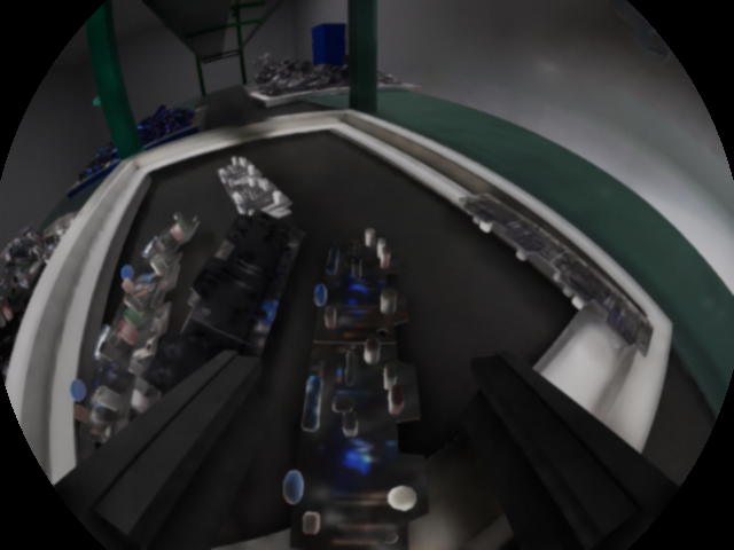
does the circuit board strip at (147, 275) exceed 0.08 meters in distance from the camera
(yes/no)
Yes.
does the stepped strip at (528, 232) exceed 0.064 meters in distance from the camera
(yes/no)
Yes.
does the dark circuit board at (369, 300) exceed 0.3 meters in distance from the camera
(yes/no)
No.
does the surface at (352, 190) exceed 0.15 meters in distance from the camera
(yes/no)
Yes.
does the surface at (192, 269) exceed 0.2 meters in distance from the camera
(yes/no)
No.
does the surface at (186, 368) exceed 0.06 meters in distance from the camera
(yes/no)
Yes.
